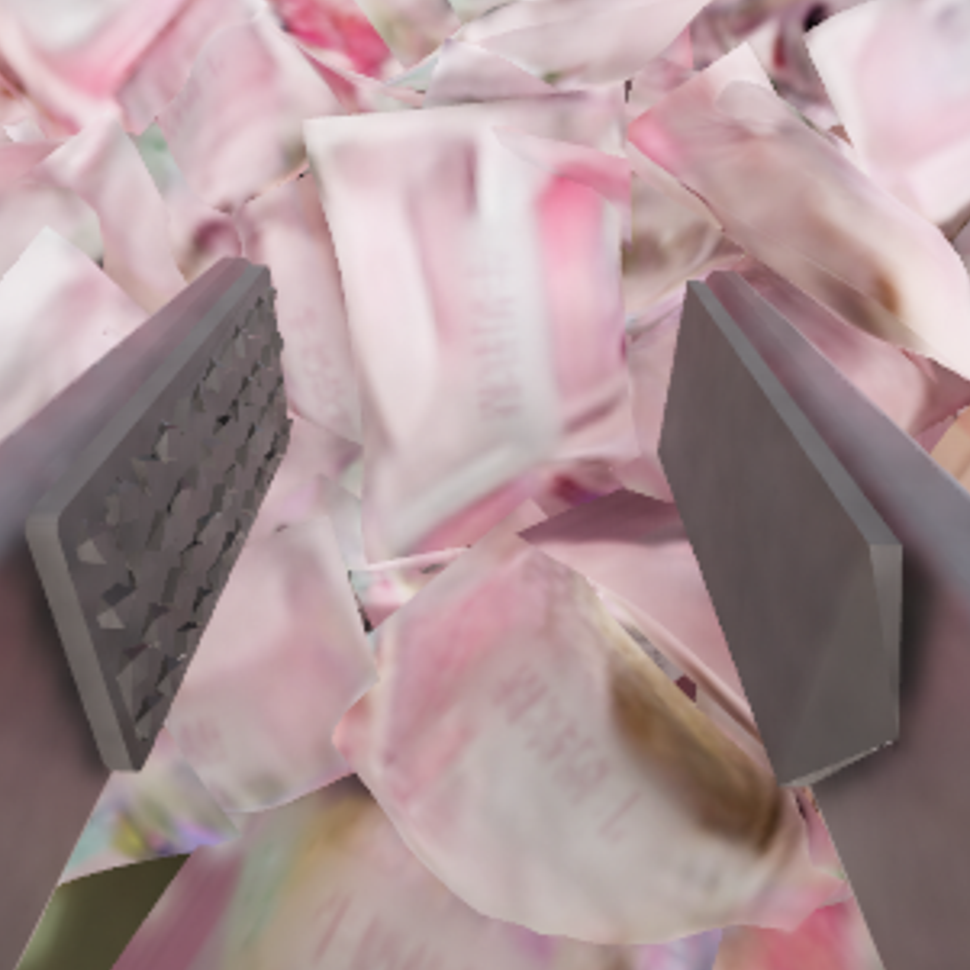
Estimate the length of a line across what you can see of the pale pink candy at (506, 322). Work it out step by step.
Actual size ≈ 4.0 cm
Opposite edges: (351, 340), (624, 309)
Size in pixels = √((624 − 351)² + (340 − 309)²) = 275 px
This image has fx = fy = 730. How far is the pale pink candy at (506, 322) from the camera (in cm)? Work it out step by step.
Distance = focal length × actual size ÷ size in pixels = 730 × 4.0 ÷ 275 = 10.6 cm
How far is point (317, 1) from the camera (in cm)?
12.9
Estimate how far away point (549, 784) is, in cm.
8.7
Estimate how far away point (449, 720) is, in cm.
9.2
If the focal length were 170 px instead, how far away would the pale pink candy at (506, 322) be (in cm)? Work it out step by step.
Distance = focal length × actual size ÷ size in pixels = 170 × 4.0 ÷ 275 = 2.5 cm
